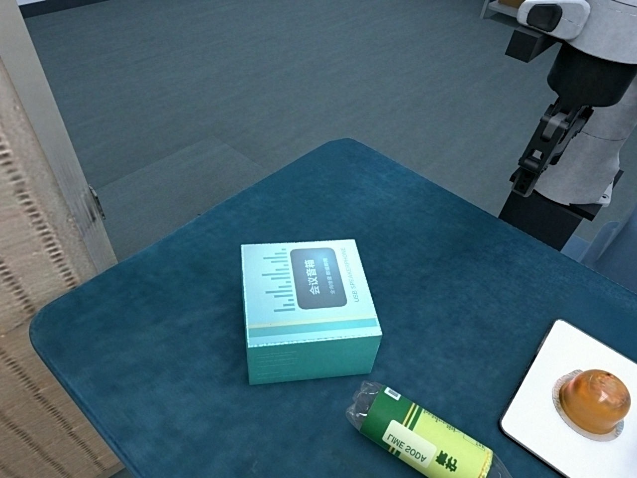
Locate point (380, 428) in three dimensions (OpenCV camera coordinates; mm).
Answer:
(68, 209, 499)

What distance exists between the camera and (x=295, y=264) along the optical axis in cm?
59.3

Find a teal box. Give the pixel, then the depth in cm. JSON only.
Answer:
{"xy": [308, 330], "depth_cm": 52.5}

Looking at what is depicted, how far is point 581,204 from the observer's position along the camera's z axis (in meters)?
0.874

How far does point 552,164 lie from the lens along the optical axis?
0.578 meters

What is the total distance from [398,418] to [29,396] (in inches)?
26.22

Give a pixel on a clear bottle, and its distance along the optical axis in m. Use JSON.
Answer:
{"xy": [423, 452], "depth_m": 0.482}

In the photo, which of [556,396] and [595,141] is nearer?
[556,396]

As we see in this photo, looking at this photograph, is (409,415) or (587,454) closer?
(409,415)

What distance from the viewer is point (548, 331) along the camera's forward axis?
66.4cm

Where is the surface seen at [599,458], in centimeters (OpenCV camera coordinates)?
(33.6, 26.2, 54.0)

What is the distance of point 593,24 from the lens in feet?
1.333

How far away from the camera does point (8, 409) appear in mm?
778

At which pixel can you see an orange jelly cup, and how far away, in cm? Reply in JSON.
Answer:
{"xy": [584, 403], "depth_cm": 54.8}

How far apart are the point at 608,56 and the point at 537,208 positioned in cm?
54.2

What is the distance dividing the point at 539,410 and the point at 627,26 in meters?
0.443

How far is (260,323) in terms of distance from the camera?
0.526 m

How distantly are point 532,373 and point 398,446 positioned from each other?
24.0 cm

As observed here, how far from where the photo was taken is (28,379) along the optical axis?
0.764 m
